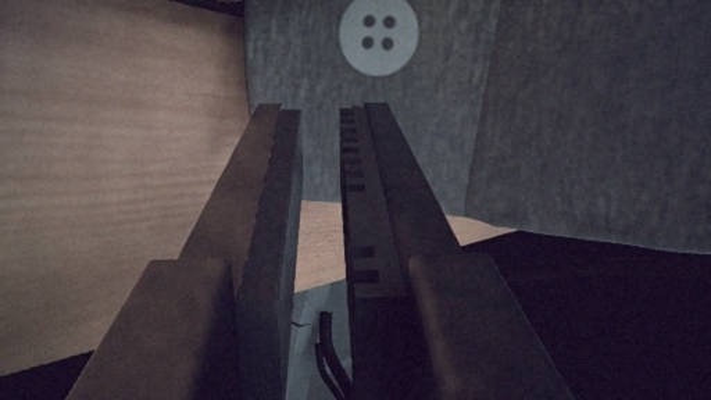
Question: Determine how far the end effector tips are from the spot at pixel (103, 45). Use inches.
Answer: 2.2

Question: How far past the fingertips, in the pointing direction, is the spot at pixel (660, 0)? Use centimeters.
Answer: 1.9

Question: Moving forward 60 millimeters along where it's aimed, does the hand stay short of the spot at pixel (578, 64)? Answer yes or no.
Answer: no

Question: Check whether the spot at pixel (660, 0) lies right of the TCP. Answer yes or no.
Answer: yes

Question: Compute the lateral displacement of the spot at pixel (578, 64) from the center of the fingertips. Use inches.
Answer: 1.9 right

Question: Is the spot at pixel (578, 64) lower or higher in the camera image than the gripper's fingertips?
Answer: higher

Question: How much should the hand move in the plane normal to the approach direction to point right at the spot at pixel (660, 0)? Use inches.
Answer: 2.3 right, 0.7 up

